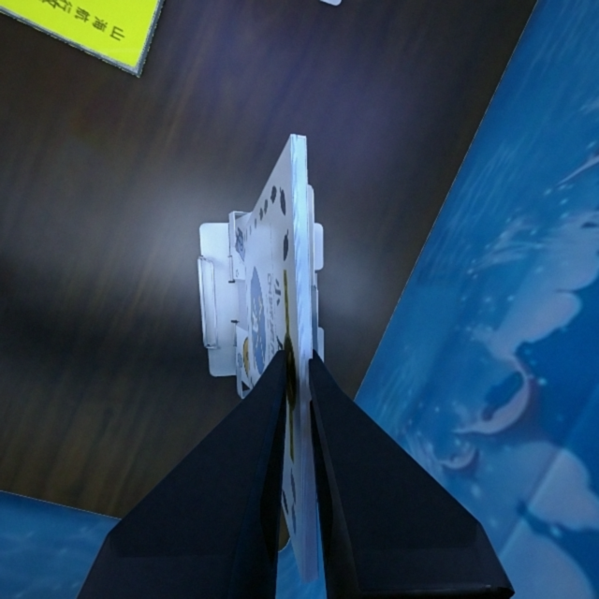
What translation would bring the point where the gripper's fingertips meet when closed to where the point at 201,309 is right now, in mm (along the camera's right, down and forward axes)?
(-129, -13, 235)

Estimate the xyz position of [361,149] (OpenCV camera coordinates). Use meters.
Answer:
(0.084, -0.203, 0.351)

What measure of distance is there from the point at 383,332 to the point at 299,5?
437mm

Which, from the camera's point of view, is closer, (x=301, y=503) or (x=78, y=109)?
(x=301, y=503)

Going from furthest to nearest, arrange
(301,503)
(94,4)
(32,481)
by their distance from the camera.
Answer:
(32,481), (94,4), (301,503)

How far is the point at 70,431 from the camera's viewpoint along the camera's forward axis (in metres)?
0.348

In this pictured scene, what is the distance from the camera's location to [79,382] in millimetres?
342

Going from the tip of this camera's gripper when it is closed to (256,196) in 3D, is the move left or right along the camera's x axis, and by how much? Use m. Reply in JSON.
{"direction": "left", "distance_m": 0.055}

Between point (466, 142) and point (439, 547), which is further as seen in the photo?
point (466, 142)

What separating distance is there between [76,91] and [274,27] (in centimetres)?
24.8

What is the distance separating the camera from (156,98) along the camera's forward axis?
314 mm

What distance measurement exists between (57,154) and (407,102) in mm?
446

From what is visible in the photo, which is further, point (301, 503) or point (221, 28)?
point (221, 28)

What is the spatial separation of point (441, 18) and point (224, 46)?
0.943 ft

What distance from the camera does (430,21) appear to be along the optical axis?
13.45 inches

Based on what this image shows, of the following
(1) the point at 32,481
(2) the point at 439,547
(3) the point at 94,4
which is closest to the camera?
(2) the point at 439,547

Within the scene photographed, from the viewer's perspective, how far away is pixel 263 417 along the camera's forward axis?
61mm

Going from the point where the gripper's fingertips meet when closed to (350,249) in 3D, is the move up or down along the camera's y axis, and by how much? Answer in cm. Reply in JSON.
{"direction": "up", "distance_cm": 9.7}

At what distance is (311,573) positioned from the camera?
0.339 feet

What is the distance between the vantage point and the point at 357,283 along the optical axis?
14.68 inches

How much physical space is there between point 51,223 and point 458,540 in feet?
1.465

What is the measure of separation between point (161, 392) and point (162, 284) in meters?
0.150

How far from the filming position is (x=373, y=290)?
37.7 centimetres

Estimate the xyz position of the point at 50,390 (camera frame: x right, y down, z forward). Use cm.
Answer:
(-32.6, 11.9, 33.9)

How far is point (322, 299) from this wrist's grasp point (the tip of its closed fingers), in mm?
263

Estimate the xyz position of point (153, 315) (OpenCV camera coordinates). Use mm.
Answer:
(-194, 22, 343)

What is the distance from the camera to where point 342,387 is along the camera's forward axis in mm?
389
